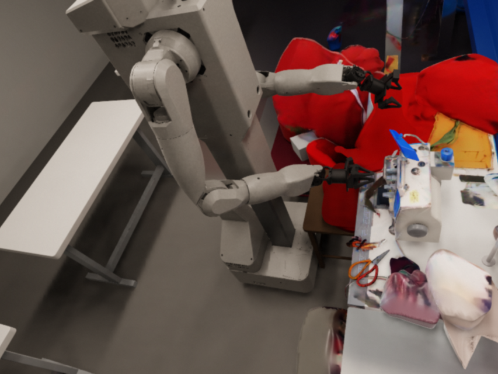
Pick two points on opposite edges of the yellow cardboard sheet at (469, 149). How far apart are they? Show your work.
True span: about 19.5 cm
Edge pixels: (454, 137), (490, 166)
Span in the image = sqrt((490 - 454)^2 + (166 - 137)^2) = 46 px
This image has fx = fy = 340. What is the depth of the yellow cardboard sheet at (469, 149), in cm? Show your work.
Distance from the camera = focal length * true span / span in the image = 340 * 19.5 / 46 = 144.1 cm
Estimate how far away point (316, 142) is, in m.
2.021
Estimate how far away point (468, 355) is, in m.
1.049
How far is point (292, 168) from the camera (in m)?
1.309
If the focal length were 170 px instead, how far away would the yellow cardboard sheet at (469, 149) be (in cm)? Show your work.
Distance from the camera = focal length * true span / span in the image = 170 * 19.5 / 46 = 72.1 cm
